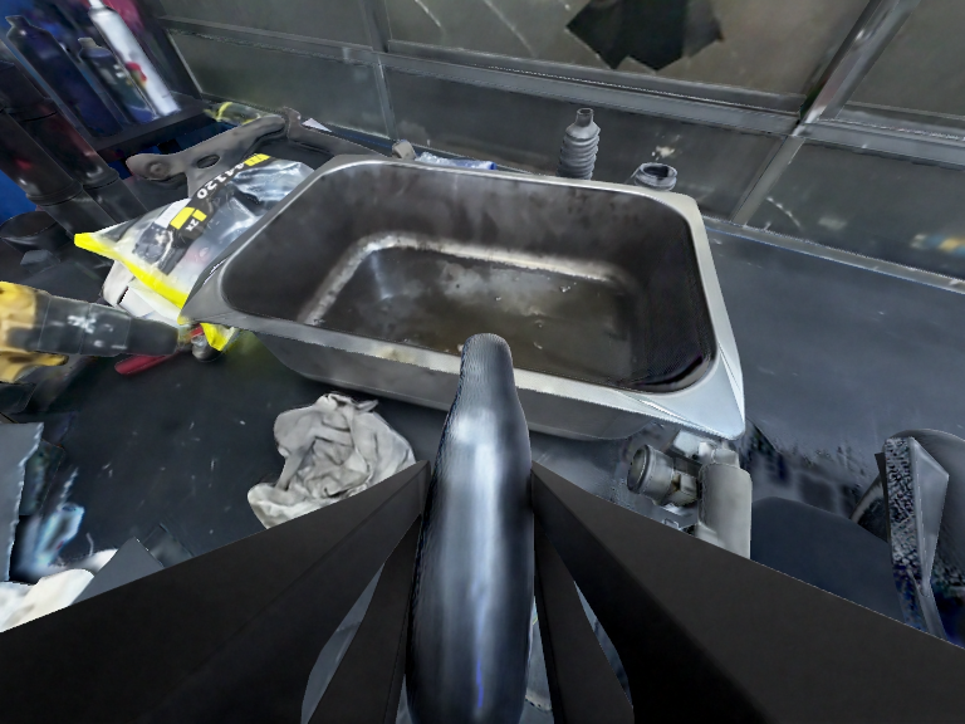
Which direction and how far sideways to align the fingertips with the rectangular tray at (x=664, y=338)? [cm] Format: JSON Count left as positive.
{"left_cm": -20.2}
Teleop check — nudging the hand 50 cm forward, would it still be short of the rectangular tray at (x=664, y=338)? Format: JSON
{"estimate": false}
